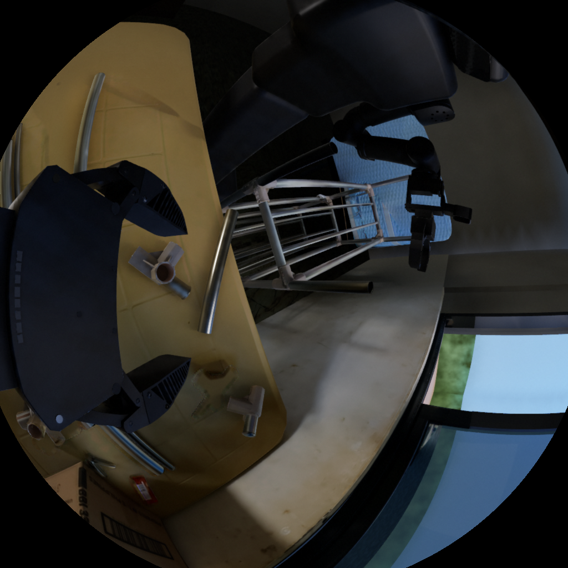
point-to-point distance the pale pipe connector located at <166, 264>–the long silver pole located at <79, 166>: 7.7 in
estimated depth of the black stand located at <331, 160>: 41.2 in
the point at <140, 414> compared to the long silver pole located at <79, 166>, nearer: the point at <140, 414>
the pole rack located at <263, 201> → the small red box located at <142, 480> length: 22.8 in
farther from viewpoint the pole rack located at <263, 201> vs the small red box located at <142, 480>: the pole rack
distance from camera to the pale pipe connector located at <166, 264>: 9.1 in
